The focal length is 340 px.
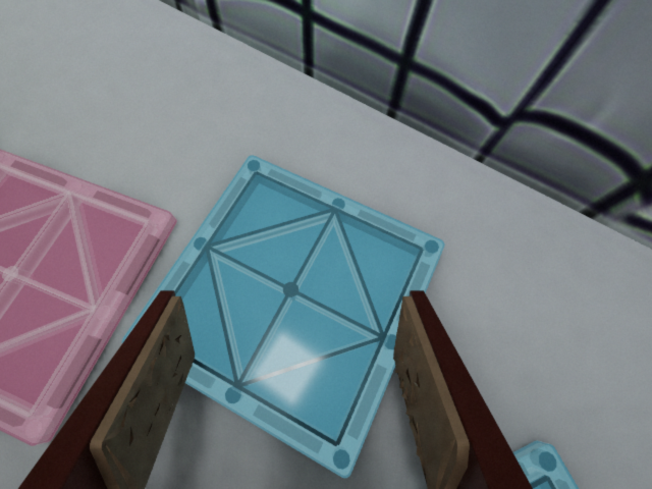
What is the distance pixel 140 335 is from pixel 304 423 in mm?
49

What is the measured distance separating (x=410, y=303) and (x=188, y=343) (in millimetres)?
60

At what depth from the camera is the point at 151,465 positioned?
0.07 meters

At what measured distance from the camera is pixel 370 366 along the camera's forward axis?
0.325 ft

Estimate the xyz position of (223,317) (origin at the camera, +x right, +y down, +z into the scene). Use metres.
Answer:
(-0.031, 0.022, 0.102)

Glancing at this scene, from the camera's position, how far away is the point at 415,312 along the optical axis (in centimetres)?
8.4

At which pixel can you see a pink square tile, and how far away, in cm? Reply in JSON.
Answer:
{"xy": [19, 309], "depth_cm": 10.1}

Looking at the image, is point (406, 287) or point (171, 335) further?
point (406, 287)

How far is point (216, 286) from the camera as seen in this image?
0.346ft

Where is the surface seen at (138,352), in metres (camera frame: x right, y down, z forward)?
(-0.039, 0.022, 0.070)

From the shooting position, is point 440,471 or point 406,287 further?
point 406,287

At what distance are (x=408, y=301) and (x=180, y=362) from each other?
0.06 m

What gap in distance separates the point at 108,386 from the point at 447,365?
0.212 feet

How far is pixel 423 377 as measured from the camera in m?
0.07

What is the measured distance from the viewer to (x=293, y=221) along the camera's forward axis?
11.4 cm

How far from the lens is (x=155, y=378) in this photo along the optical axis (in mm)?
73

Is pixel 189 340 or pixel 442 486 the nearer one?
pixel 442 486

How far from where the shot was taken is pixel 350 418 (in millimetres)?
94
